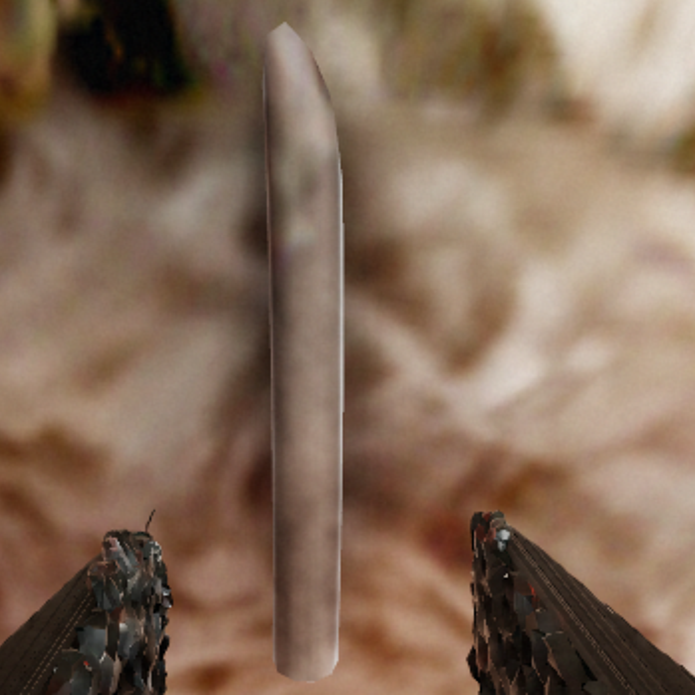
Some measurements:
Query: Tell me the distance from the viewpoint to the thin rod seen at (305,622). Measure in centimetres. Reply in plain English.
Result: In this image, the depth of the thin rod seen at (305,622) is roughly 11.1 cm.
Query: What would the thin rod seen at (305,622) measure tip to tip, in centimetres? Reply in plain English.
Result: The maximum extent of the thin rod seen at (305,622) is roughly 8.0 cm.
